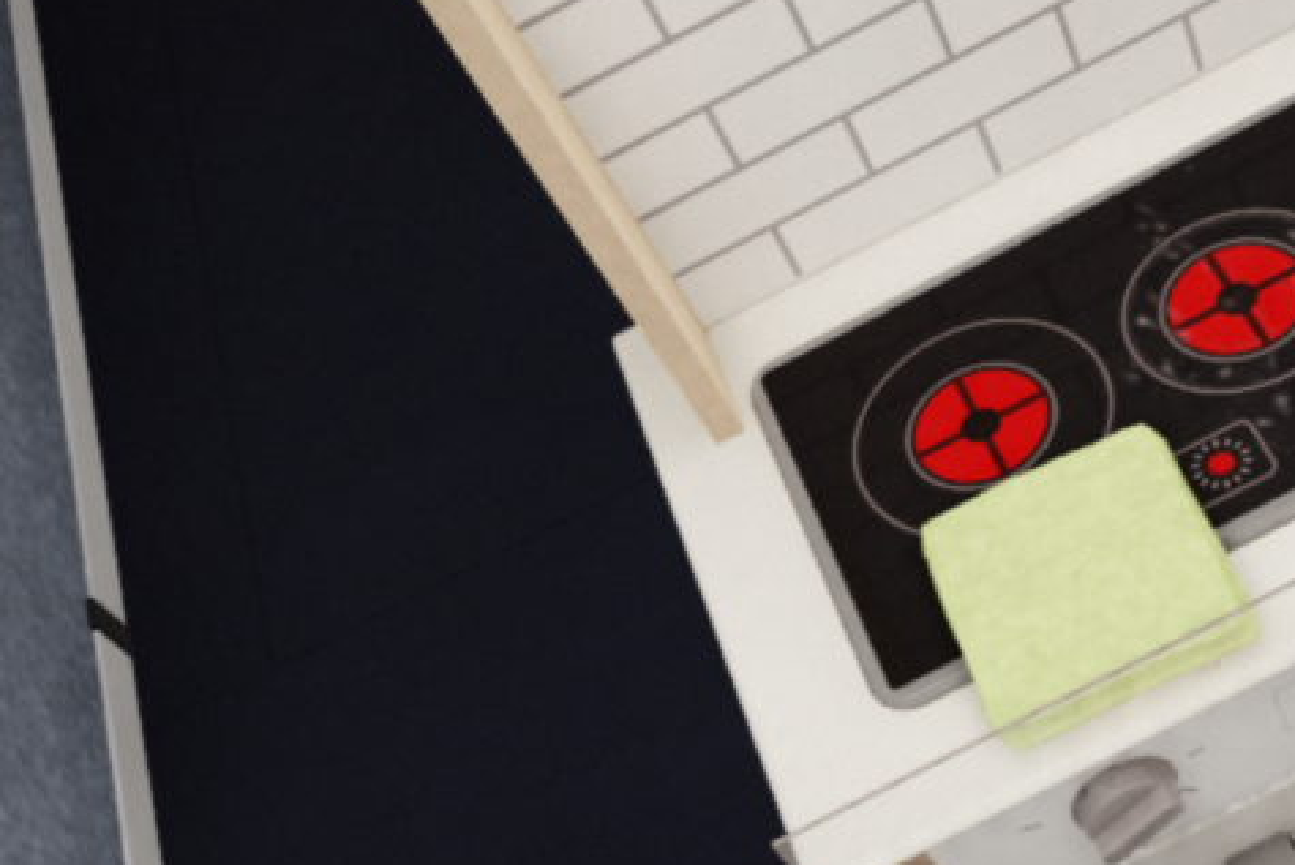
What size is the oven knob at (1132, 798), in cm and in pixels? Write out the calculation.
Actual size ≈ 4.2 cm
Endpoints: (1087, 835), (1173, 766)
Size in the image = √((1173 − 1087)² + (835 − 766)²) = 110 px
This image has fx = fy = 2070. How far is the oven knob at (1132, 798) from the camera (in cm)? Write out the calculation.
Depth = focal length × actual size / size in the image = 2070 × 4.2 / 110 = 79.0 cm
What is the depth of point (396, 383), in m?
1.802
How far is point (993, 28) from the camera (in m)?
0.891
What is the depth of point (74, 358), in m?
1.934
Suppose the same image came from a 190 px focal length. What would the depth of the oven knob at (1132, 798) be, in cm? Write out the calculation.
Depth = focal length × actual size / size in the image = 190 × 4.2 / 110 = 7.3 cm
